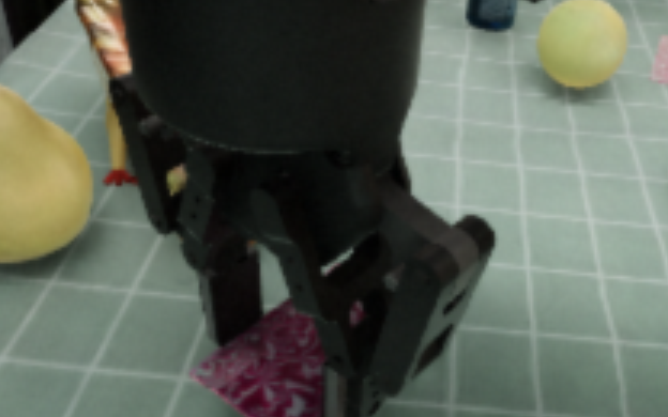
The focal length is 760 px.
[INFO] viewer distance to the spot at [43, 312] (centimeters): 35.8
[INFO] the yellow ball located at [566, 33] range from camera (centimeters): 49.9
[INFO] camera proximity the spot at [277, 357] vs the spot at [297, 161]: spot at [297, 161]
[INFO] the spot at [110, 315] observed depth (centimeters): 35.8
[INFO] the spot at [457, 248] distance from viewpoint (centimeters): 18.9
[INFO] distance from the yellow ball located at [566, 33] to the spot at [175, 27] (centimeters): 39.1
